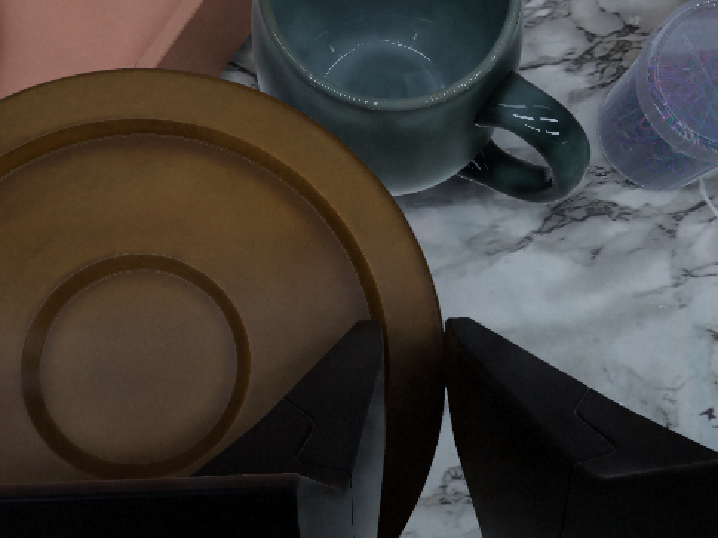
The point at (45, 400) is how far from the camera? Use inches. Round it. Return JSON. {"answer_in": 4}
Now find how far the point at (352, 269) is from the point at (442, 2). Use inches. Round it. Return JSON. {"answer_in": 8}
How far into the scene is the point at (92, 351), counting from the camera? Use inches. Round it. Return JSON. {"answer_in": 5}
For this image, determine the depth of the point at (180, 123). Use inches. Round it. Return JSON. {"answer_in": 5}
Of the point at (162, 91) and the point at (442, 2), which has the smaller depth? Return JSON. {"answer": "point at (162, 91)"}
